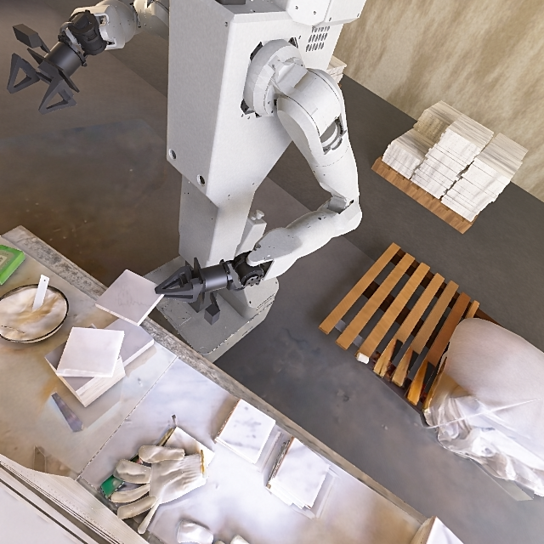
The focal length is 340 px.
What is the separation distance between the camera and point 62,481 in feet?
1.928

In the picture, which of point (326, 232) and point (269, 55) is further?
point (326, 232)

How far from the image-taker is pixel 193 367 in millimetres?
862

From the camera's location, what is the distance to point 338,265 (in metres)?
2.342

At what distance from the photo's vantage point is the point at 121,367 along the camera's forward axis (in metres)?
0.750

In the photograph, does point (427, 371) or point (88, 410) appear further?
point (427, 371)

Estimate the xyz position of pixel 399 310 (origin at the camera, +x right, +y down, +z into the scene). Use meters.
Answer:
(0.791, 0.239, 2.095)

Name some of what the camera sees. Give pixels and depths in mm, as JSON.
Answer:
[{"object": "white glove", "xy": [178, 471], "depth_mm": 693}, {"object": "white tile", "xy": [127, 289], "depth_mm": 719}, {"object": "blade", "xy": [64, 408], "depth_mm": 725}]

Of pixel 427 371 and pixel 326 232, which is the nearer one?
pixel 326 232

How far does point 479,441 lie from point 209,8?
203.9cm

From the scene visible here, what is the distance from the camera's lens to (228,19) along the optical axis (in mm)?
603

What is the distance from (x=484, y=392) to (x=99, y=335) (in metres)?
1.848

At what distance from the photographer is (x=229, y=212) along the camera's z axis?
1.064 m

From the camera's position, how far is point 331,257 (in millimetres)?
2368

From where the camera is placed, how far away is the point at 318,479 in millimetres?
753

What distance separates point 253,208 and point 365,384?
1.387m

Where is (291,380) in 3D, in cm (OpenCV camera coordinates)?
(10.0, 56.5, 176.7)

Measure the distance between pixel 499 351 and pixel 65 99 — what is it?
88.59 inches
